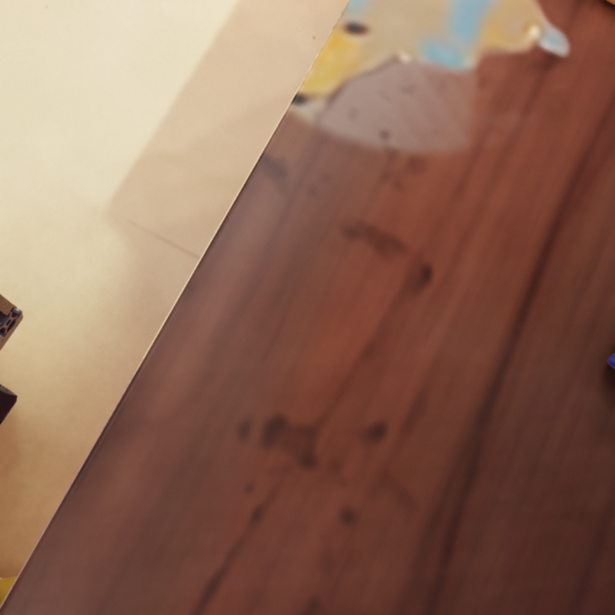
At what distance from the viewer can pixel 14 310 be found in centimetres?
63.4

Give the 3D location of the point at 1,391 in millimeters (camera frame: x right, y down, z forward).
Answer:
(-337, 93, 766)

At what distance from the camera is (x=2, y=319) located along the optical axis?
24.31 inches

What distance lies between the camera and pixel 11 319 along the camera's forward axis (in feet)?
2.05

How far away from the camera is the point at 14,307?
0.62 meters

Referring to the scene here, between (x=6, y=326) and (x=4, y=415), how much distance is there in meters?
0.22

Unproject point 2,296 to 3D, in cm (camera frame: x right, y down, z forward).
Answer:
(-25.6, -0.9, 58.3)

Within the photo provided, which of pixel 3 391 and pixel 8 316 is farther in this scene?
pixel 3 391

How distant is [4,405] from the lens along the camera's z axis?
77.9 centimetres

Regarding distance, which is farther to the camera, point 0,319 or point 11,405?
point 11,405

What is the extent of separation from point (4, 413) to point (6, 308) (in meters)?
0.24

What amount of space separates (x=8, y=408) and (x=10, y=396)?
0.065 feet

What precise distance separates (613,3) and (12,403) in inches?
31.78

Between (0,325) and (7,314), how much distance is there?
12 millimetres

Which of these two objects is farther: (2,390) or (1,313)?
(2,390)

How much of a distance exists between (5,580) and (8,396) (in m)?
0.20

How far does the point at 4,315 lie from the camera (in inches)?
24.36

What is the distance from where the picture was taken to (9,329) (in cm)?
63.5

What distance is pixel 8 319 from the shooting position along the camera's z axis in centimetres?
61.8

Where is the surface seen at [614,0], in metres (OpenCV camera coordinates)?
(0.048, -0.048, 0.108)

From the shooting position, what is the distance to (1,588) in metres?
0.74
